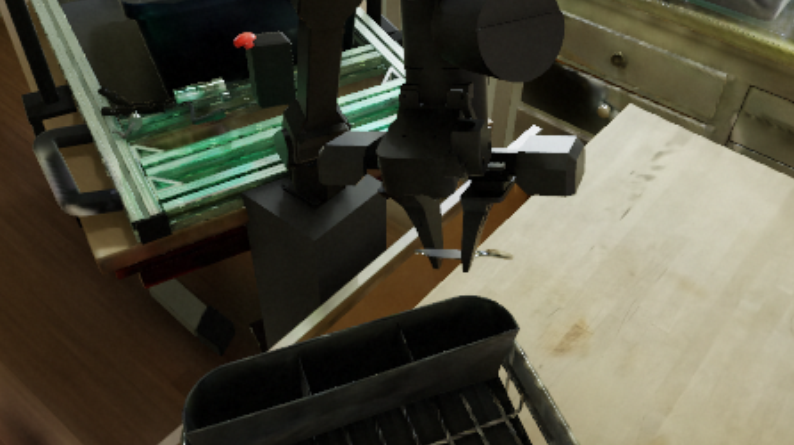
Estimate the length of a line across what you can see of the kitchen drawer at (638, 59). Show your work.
Actual span ≈ 10.5 cm
Edges: (628, 85), (645, 42)
Apparent span = sqrt((645 - 628)^2 + (85 - 42)^2) = 46 px
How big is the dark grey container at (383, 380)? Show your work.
Actual span ≈ 31.1 cm
Edges: (183, 429), (514, 319)
Apparent span = sqrt((514 - 183)^2 + (429 - 319)^2) = 349 px
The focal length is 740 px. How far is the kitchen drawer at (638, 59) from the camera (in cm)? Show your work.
Depth = focal length * actual span / apparent span = 740 * 10.5 / 46 = 168.9 cm
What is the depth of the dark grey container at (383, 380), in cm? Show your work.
Depth = focal length * actual span / apparent span = 740 * 31.1 / 349 = 65.9 cm
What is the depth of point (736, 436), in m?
0.79
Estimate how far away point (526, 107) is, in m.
1.89
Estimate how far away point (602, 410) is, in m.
0.81
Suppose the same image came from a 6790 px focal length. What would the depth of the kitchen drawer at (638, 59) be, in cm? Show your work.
Depth = focal length * actual span / apparent span = 6790 * 10.5 / 46 = 1549.9 cm
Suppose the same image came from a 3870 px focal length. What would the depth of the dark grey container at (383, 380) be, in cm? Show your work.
Depth = focal length * actual span / apparent span = 3870 * 31.1 / 349 = 344.9 cm
